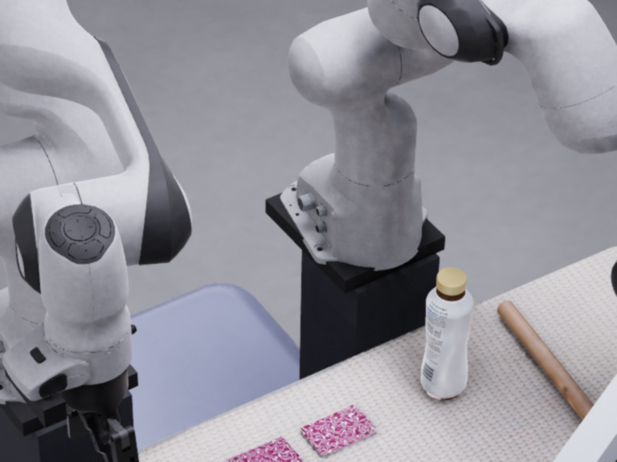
What depth does the camera see the white bottle located at (x=451, y=372) at? Give it in m.
2.93 m
From this vantage point, how far off is point (x=412, y=358)? Give it in m.
3.03 m
depth from camera for the pink patterned rectangle located at (x=324, y=439)
Give it in m.
2.91 m
If you measured straight from the pink patterned rectangle located at (x=324, y=439) to the brown wooden rolling pin located at (x=527, y=336) with a ruler, what would you get? Give it in m.
0.32 m
depth of the brown wooden rolling pin located at (x=527, y=336)
Give it in m.
3.03 m
Distance between point (x=267, y=325) and the white bottle located at (x=451, y=372) please
Give it in m.
0.74 m
